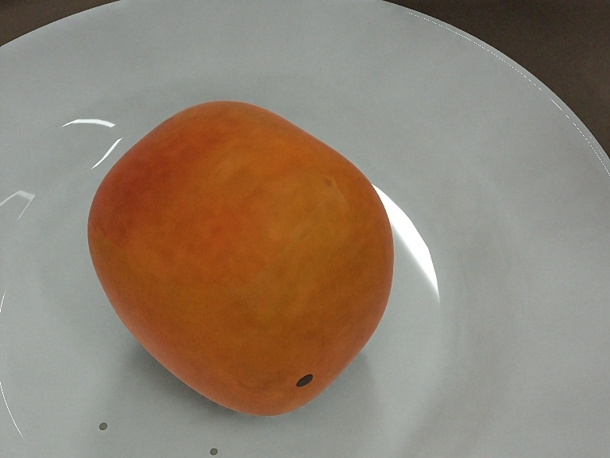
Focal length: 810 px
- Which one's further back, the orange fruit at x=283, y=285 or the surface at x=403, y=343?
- The surface at x=403, y=343
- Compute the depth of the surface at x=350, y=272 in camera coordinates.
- 17.1 cm
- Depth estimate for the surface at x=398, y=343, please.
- 22.4 cm
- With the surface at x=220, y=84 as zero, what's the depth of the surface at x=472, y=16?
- 4.4 cm
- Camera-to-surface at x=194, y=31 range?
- 27.6 cm
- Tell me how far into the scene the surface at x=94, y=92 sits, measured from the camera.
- 26.7 cm
